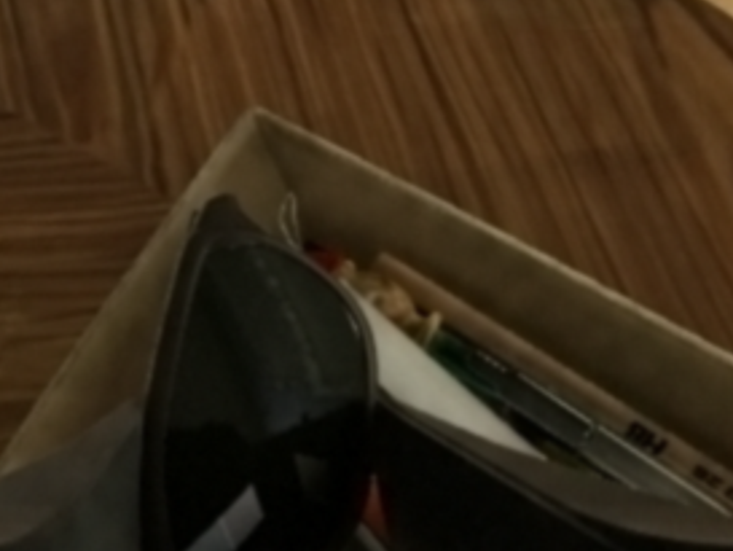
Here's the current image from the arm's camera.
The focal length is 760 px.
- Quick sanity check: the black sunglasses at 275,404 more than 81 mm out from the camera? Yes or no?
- Yes
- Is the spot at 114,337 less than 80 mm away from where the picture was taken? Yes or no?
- No
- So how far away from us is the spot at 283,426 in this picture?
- 124 mm
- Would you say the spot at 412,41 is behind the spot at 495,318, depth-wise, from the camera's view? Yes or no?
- Yes
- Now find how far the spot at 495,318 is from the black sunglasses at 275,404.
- 125 mm
